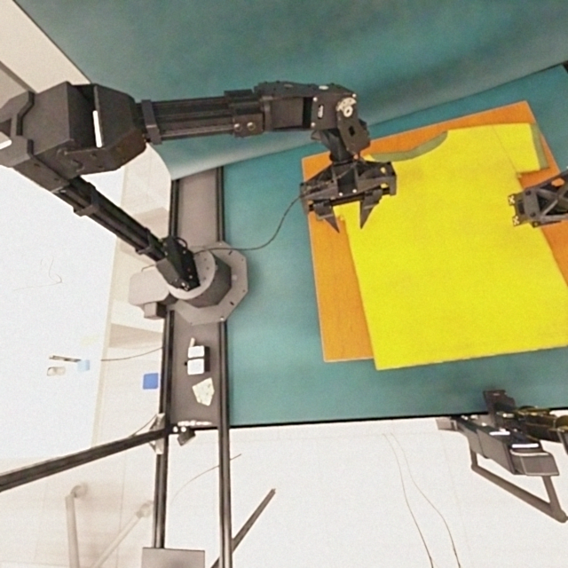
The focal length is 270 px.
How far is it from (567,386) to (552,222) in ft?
0.982

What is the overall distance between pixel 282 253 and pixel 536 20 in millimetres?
710

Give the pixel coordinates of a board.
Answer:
(335, 321)

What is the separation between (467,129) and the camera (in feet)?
1.756

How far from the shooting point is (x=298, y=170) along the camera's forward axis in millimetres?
745

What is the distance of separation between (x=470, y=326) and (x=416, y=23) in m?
0.602

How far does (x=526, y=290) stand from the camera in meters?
0.430

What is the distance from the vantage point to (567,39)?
1.947 ft

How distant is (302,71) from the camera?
61.7 centimetres

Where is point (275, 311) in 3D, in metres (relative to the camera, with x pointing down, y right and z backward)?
(0.064, -0.020, -0.645)

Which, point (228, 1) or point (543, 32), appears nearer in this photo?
point (228, 1)

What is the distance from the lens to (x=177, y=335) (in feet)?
2.290

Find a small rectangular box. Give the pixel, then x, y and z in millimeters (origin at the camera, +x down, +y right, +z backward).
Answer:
[200, 361], at (178, -192, -629)

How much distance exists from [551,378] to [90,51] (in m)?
1.053

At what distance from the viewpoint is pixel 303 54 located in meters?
0.585

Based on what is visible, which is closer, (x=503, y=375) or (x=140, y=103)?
(x=140, y=103)

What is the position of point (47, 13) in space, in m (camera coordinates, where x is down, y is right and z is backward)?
(-0.479, -0.419, -0.486)

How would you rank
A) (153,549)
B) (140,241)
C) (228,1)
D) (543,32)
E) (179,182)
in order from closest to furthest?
(140,241), (228,1), (153,549), (543,32), (179,182)

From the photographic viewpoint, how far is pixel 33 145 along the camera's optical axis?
0.251m
